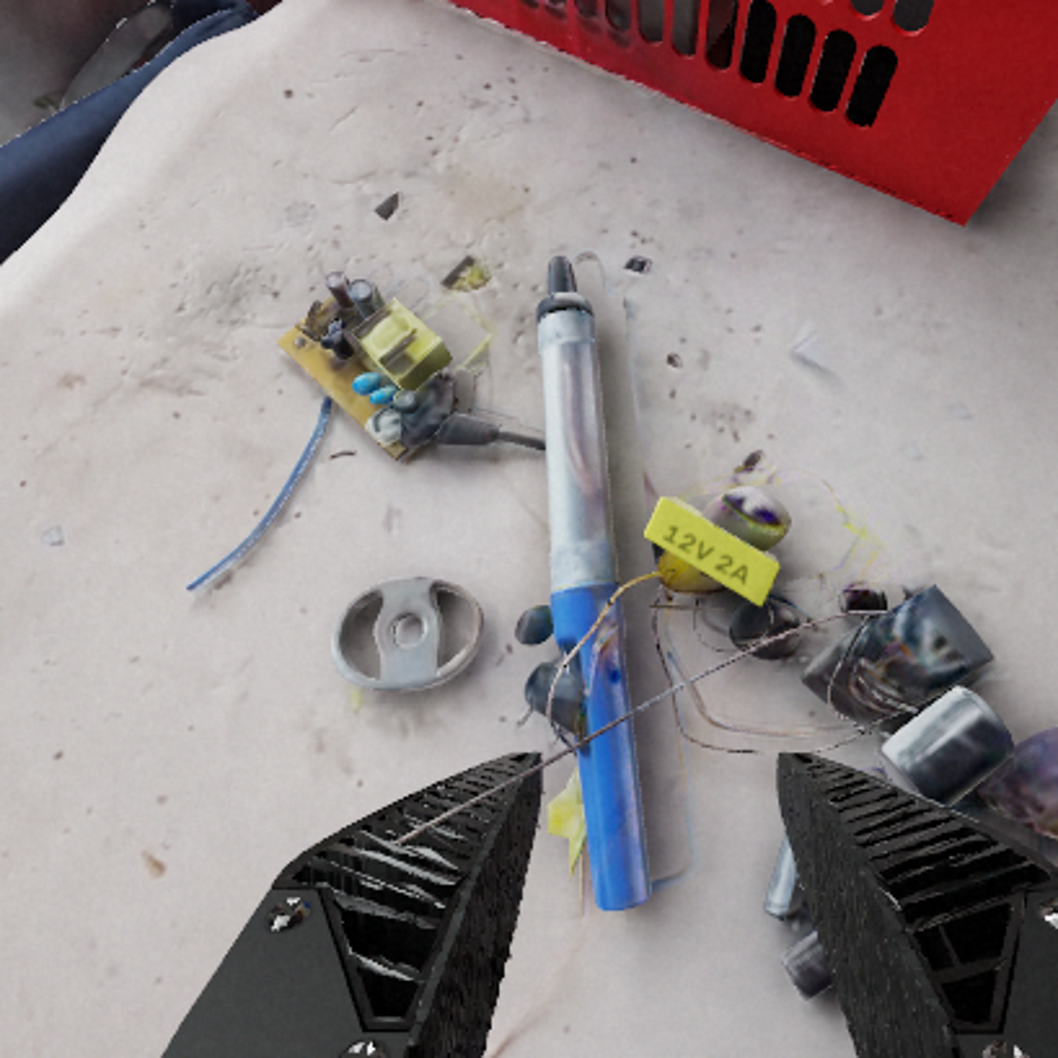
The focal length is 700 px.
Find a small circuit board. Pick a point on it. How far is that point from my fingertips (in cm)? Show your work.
Where the fingertips would meet: pixel (659, 765), depth ≈ 14.2 cm
Small circuit board: pixel (412, 399), depth ≈ 20.4 cm
Forward = object depth - fingertip depth = 20.4 - 14.2 = 6.2 cm
Right of the fingertips ≈ -7.0 cm
Down from the fingertips ≈ -7.9 cm
Distance = √(forward² + right² + down²) = √(6.2² + (-7.0)² + (-7.9)²) = 12.2 cm
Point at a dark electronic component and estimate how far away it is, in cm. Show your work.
Position in the image: (893, 671)
Edges: (833, 709), (962, 615)
Span in the image = √((962 - 833)² + (709 - 615)²) = 160 px
True span ≈ 4.3 cm
Distance = focal length · true span / span in the image = 700 · 4.3 / 160 = 18.8 cm
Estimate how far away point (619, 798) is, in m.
0.164
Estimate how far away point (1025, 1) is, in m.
0.173
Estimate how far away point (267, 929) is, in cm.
8.3
